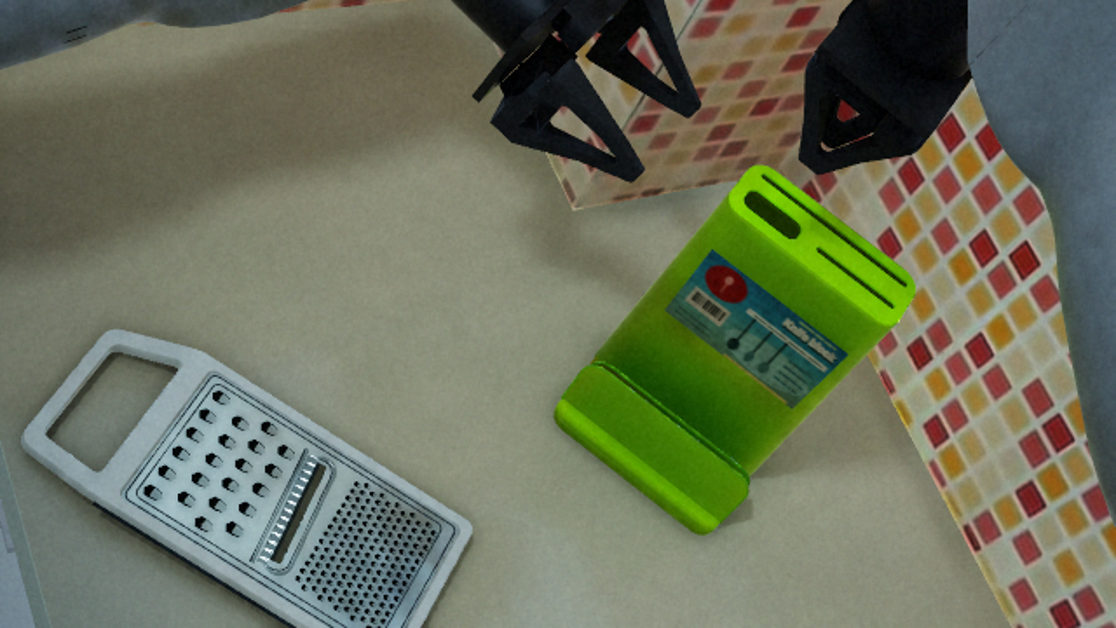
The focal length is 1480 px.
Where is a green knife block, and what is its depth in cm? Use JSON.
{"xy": [748, 370], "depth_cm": 91.4}
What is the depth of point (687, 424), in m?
0.94
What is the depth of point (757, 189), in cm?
85.1
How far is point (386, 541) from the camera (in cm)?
87.4
